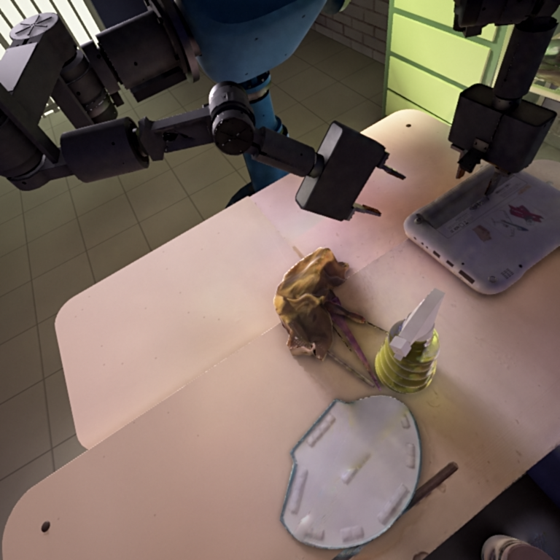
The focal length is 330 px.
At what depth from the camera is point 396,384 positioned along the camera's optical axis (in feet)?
1.553

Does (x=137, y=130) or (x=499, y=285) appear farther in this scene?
(x=499, y=285)

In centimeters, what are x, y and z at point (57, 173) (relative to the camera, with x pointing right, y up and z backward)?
(-31.9, 15.2, -47.8)

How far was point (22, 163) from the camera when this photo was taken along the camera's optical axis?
0.447 meters

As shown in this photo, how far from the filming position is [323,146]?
51.9 centimetres

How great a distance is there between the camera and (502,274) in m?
0.547

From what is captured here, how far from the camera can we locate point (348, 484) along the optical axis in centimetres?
45.3

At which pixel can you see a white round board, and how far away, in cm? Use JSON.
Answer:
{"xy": [347, 472], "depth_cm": 46.1}

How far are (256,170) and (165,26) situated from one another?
0.536m

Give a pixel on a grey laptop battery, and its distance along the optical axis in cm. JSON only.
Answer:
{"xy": [448, 210], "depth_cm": 62.2}

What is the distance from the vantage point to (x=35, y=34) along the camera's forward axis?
0.521 meters

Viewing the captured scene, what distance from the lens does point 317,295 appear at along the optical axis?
0.591m

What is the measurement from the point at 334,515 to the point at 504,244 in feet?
1.651

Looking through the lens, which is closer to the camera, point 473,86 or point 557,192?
point 473,86

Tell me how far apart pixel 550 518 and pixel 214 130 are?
0.768 meters

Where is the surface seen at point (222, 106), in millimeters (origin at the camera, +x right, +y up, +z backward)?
(-78, 233, -447)

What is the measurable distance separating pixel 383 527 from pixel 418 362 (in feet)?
0.718

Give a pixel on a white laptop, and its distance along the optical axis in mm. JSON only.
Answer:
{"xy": [528, 235], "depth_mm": 574}

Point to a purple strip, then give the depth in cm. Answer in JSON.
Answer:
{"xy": [340, 320], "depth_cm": 58.6}

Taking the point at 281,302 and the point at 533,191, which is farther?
the point at 533,191

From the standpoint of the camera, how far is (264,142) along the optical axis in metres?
0.456
